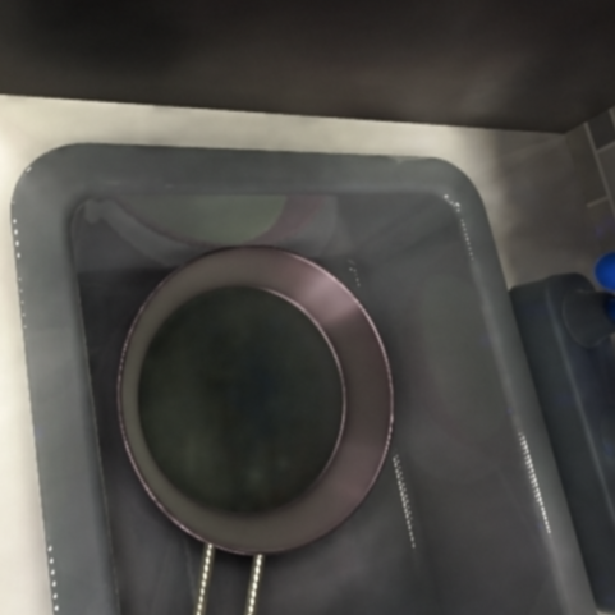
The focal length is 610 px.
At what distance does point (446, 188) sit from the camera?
0.257 metres

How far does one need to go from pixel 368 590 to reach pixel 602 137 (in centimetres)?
24.1

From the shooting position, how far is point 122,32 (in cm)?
16.0

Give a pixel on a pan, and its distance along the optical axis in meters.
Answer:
[252,411], 0.267 meters

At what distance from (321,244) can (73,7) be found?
0.157 m

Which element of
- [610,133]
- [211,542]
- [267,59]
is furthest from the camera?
[610,133]

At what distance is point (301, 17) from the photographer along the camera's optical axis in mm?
169

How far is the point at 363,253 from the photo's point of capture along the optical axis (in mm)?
304

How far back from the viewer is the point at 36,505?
0.159m

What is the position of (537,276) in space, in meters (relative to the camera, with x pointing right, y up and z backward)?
(0.105, 0.014, -0.277)

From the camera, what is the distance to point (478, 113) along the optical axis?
0.264 m

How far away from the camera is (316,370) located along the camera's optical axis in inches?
11.33

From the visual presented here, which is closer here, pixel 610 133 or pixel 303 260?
pixel 303 260

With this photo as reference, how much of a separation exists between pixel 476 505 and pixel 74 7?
23.6 centimetres

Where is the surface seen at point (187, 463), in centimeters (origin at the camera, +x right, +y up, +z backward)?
(-4.8, -6.2, -24.9)

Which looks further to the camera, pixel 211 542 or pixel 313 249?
pixel 313 249

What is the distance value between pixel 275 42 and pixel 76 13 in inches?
2.27

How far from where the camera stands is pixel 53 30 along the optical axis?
153 mm
